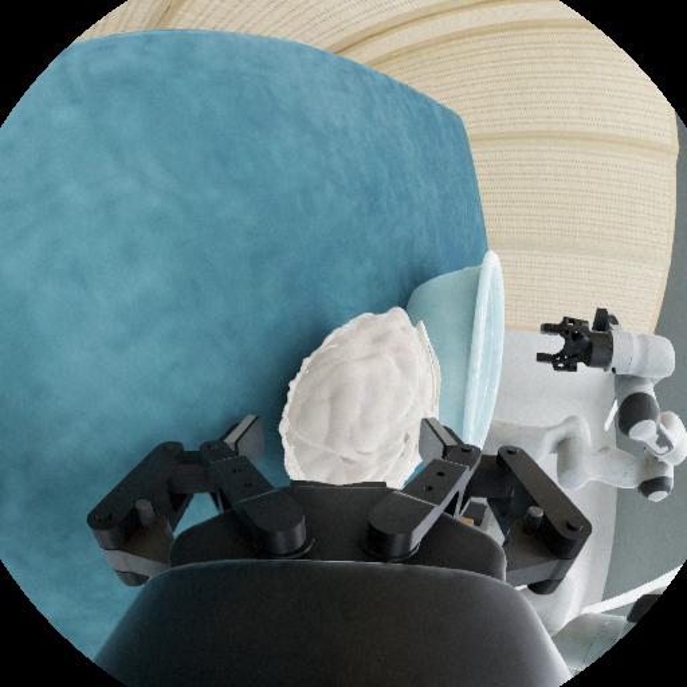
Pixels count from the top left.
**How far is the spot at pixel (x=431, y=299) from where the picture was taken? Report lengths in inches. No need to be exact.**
11 inches

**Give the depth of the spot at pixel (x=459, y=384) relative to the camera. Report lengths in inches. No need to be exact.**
9 inches

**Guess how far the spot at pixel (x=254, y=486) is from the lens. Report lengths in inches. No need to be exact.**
3 inches

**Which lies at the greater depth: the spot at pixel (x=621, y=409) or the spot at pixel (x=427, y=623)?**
the spot at pixel (x=621, y=409)

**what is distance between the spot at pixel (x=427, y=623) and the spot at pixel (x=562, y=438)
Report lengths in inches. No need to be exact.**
35 inches

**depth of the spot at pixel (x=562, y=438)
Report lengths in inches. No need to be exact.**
24 inches

